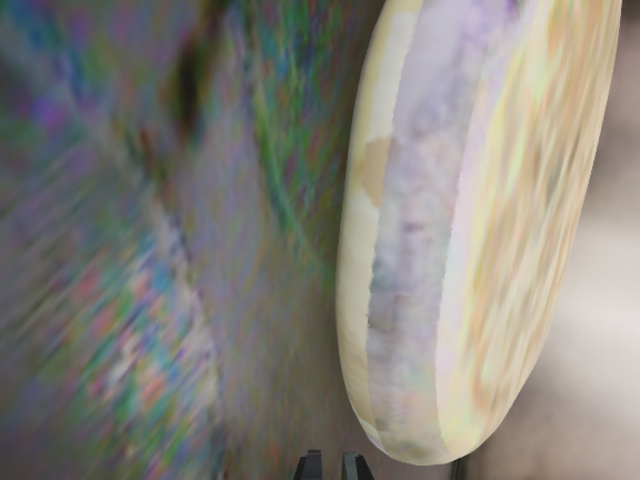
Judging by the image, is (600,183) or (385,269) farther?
(600,183)

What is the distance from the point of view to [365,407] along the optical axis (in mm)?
130

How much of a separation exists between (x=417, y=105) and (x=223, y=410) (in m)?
0.049

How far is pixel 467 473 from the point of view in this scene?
26.8 cm

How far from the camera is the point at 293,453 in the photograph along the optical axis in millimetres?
138

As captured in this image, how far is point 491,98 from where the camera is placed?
10.7 centimetres

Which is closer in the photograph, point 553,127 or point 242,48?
point 242,48

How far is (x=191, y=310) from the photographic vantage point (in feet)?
0.318

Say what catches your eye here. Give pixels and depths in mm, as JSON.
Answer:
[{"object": "pale pie", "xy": [527, 108], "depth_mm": 122}]

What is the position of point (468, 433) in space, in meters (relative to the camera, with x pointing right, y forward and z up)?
(0.027, 0.146, -0.035)

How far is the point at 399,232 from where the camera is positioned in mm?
110

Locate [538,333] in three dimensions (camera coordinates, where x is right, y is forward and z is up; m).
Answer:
(0.051, 0.190, -0.022)

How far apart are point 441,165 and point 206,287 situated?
35 mm

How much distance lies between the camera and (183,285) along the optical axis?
0.094 m

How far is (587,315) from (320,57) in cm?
16.0

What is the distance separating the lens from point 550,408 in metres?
0.247

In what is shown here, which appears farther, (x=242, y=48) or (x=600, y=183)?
(x=600, y=183)

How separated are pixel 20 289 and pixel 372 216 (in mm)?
53
